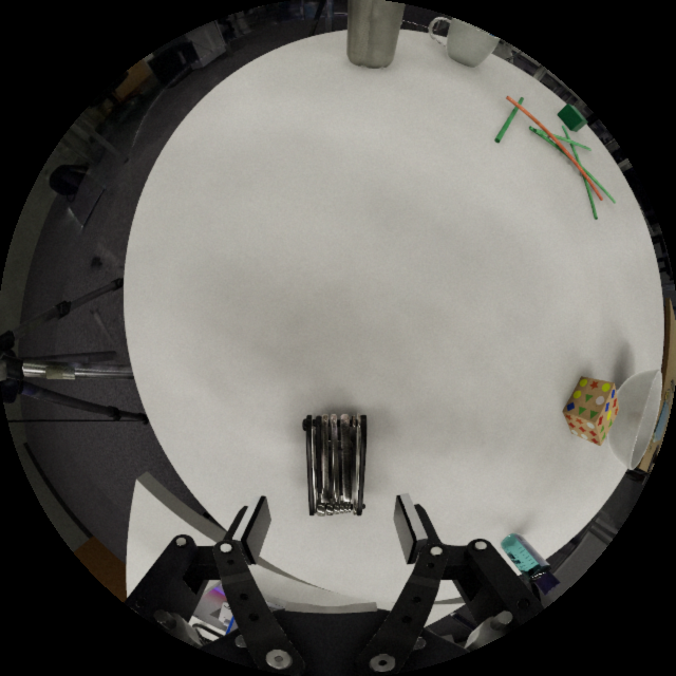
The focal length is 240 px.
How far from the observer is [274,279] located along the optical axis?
17.2 centimetres

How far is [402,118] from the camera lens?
0.559ft

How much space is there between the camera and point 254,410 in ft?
0.567

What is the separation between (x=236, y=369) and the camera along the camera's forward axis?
0.172 meters

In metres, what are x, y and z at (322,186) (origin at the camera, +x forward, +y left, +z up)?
(0.171, 0.013, 0.129)

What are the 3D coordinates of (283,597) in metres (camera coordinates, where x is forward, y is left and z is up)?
(0.179, 0.077, -0.368)

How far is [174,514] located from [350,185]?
0.401 m

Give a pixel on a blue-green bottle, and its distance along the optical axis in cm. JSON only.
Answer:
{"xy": [513, 538], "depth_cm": 16.5}

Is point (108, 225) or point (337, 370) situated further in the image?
point (108, 225)

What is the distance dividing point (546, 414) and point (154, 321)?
40.9cm

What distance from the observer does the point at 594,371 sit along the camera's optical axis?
0.174m

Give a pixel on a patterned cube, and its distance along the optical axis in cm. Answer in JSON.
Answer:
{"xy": [580, 411], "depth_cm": 14.9}

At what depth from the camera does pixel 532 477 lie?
17.5 cm

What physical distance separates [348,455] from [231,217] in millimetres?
211

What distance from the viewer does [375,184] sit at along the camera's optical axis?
0.171 meters

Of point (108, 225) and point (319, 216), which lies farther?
point (108, 225)

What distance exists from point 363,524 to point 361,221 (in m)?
0.272

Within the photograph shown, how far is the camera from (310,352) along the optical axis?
17.3 cm

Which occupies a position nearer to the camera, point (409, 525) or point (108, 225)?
point (409, 525)
